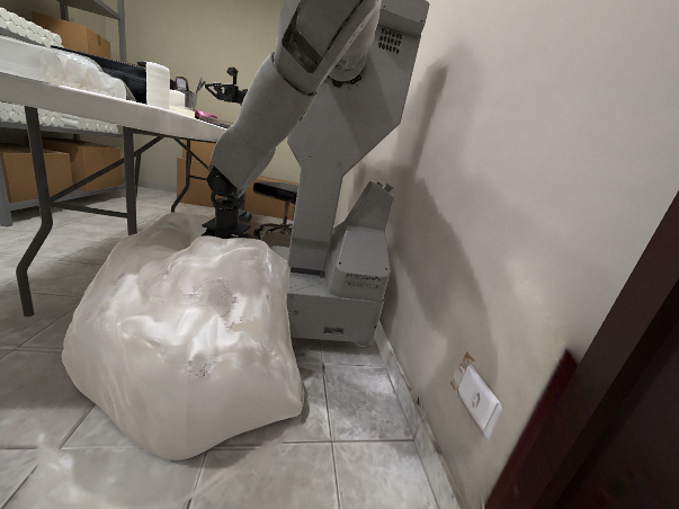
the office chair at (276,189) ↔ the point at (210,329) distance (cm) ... 146.2
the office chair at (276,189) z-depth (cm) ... 192.8
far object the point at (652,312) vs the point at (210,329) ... point at (210,329)
